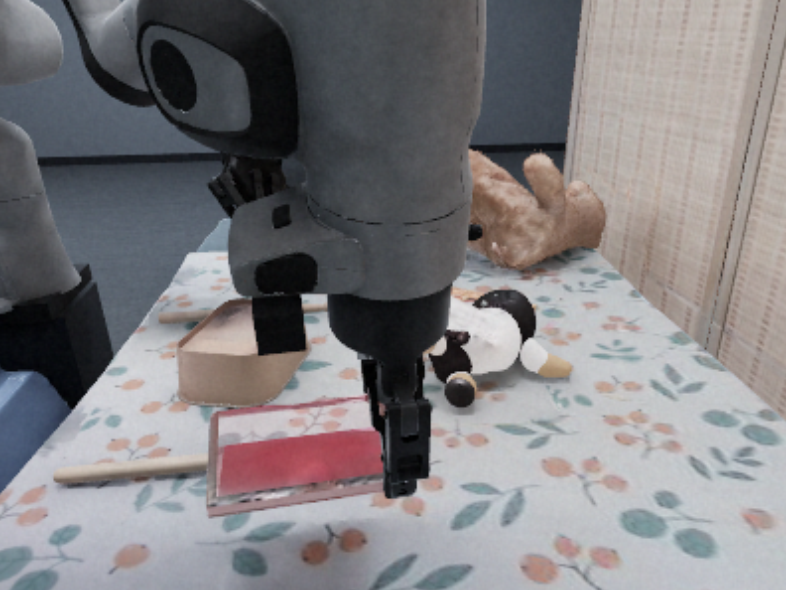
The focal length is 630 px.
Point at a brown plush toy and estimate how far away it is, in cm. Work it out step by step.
Location: (526, 231)
Edges: (536, 261), (538, 155)
Size in pixels = sqrt((538 - 536)^2 + (261 - 155)^2) = 106 px
Real size: about 17.0 cm
Depth = focal length * real size / size in pixels = 630 * 17.0 / 106 = 101.0 cm
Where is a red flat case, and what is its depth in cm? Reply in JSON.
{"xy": [344, 440], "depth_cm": 45.0}
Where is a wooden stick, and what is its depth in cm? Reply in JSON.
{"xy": [126, 467], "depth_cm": 55.4}
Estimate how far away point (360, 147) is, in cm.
28.1
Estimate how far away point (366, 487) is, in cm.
42.4
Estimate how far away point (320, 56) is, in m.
0.263
